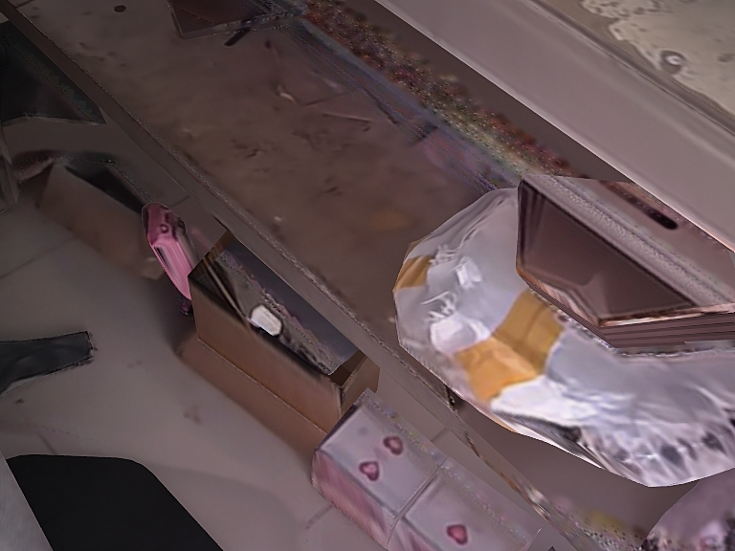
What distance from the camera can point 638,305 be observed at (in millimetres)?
638

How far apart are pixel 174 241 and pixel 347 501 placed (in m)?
0.40

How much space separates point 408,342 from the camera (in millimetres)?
687

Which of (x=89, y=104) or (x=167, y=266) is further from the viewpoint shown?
(x=89, y=104)

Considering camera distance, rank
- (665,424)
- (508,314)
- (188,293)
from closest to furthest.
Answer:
1. (665,424)
2. (508,314)
3. (188,293)

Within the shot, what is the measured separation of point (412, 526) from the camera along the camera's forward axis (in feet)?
3.39

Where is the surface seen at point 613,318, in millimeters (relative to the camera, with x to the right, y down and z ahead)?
(177, 31, 633)

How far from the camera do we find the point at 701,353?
2.187 feet

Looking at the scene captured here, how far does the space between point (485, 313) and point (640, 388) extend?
0.424 feet

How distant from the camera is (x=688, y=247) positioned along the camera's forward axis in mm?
666

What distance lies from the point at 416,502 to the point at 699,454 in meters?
0.47

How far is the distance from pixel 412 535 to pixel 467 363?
0.43 meters

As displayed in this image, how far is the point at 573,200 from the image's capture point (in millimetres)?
695

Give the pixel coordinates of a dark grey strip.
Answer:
(58, 349)

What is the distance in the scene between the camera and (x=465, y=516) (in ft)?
3.44

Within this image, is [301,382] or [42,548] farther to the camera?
[301,382]

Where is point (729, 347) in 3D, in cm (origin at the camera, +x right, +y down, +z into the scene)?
(27.6, 5.5, 67.0)

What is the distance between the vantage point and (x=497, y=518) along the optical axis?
3.443ft
